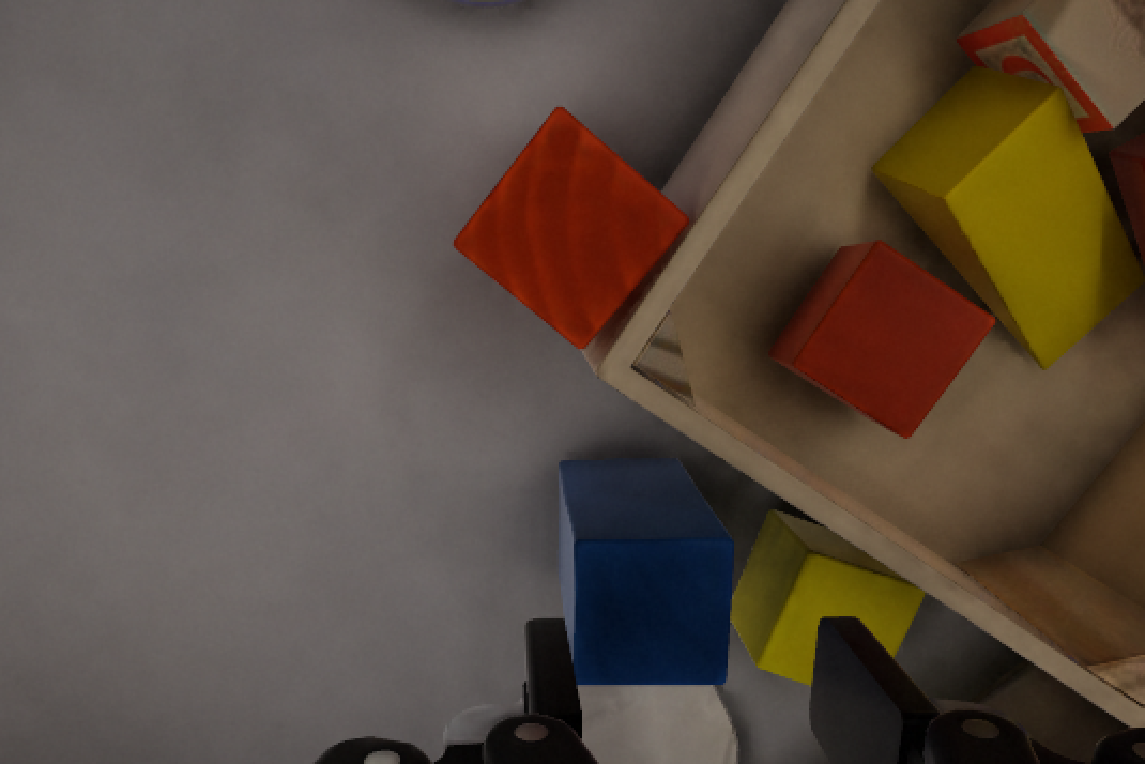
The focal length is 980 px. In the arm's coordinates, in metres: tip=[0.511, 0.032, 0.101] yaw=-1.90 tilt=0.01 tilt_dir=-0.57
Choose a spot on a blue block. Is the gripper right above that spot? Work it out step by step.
Blue block: at (640, 621)
Spot straight below the gripper: (673, 628)
Error right in the picture ≈ -0.007 m
Error up in the picture ≈ 0.002 m
Picture right, in the arm's axes = (cos(yaw), sin(yaw)) = (cos(-1.90), sin(-1.90)) = (-0.323, -0.946)
Picture up, in the arm's axes = (-sin(yaw), cos(yaw)) = (0.946, -0.323)
Move = error right × picture right + error up × picture up = -0.007 × (-0.323, -0.946) + 0.002 × (0.946, -0.323) = (0.004, 0.006) m
Goal = tip + move = (0.511, 0.032) + (0.004, 0.006) = (0.515, 0.038) m
Length of the move = √(0.004² + 0.006²) = 0.007 m
Lined up (within 0.02 m)? 0.007 < 0.02, so yes
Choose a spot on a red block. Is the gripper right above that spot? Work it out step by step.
Red block: at (568, 262)
Spot straight below the gripper: (673, 628)
Error right in the picture ≈ -0.022 m
Error up in the picture ≈ 0.067 m
Picture right, in the arm's axes = (cos(yaw), sin(yaw)) = (cos(-1.90), sin(-1.90)) = (-0.323, -0.946)
Picture up, in the arm's axes = (-sin(yaw), cos(yaw)) = (0.946, -0.323)
Move = error right × picture right + error up × picture up = -0.022 × (-0.323, -0.946) + 0.067 × (0.946, -0.323) = (0.070, -0.001) m
Goal = tip + move = (0.511, 0.032) + (0.070, -0.001) = (0.581, 0.031) m
Length of the move = √(0.070² + (-0.001)²) = 0.070 m
Lined up (within 0.02 m)? 0.070 ≥ 0.02, so no
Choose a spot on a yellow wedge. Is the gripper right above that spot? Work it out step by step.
Yellow wedge: at (1034, 193)
Spot straight below the gripper: (673, 628)
Error right in the picture ≈ 0.076 m
Error up in the picture ≈ 0.080 m
Picture right, in the arm's axes = (cos(yaw), sin(yaw)) = (cos(-1.90), sin(-1.90)) = (-0.323, -0.946)
Picture up, in the arm's axes = (-sin(yaw), cos(yaw)) = (0.946, -0.323)
Move = error right × picture right + error up × picture up = 0.076 × (-0.323, -0.946) + 0.080 × (0.946, -0.323) = (0.051, -0.098) m
Goal = tip + move = (0.511, 0.032) + (0.051, -0.098) = (0.562, -0.066) m
Length of the move = √(0.051² + (-0.098)²) = 0.110 m
Lined up (within 0.02 m)? 0.110 ≥ 0.02, so no
